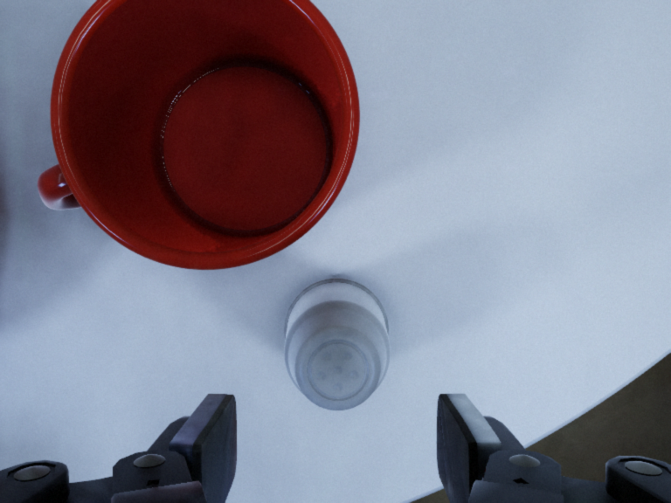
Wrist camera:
[request] Can you measure the grey shaker at (339, 311) to the red cup at (212, 186)? Tell me briefly.
[reply] About 9.0 cm, straight-line.
[request] The red cup at (212, 186) vs the grey shaker at (339, 311), which is nearer the lens? Tell me briefly.
[reply] The grey shaker is the nearer one.
[request] From where this photo was taken, how far away is point (141, 31)? Tell me briefly.
[reply] The depth is 18.9 cm.
[request] Camera distance of point (178, 337)? Tell me briefly.
[reply] Its depth is about 25.5 cm.
[request] How far away from the viewer does point (302, 189) sit? Tell me briefly.
[reply] The camera is 24.8 cm from point (302, 189).
